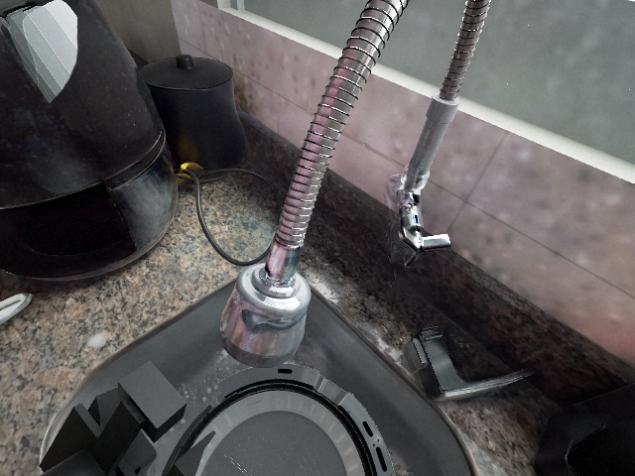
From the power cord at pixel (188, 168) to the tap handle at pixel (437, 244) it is 16 inches.
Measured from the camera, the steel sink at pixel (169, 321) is 15 inches away.
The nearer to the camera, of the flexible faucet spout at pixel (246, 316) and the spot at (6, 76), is the flexible faucet spout at pixel (246, 316).
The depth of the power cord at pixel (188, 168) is 19 inches.
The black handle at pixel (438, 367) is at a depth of 13 inches.
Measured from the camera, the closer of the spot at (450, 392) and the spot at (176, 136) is the spot at (450, 392).
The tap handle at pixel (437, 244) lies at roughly 11 inches from the camera.
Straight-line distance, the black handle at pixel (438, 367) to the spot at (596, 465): 6 inches.
